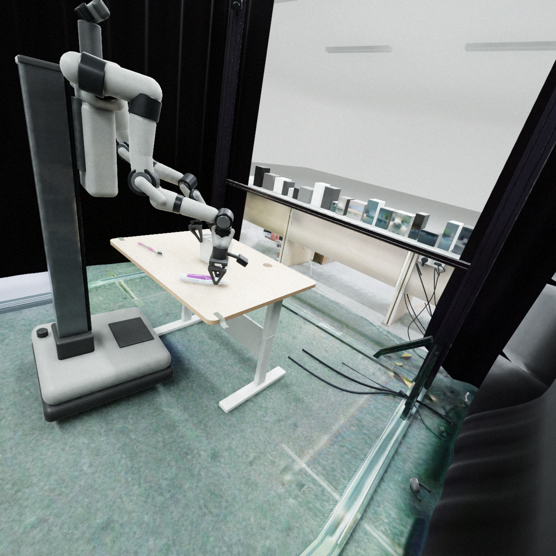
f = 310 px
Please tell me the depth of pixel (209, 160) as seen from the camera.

approximately 272 cm

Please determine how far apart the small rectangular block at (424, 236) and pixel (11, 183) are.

approximately 268 cm

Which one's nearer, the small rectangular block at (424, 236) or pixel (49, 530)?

pixel (49, 530)

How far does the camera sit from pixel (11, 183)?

approximately 186 cm

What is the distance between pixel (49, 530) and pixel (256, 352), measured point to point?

approximately 91 cm

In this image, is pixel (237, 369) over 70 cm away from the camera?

yes

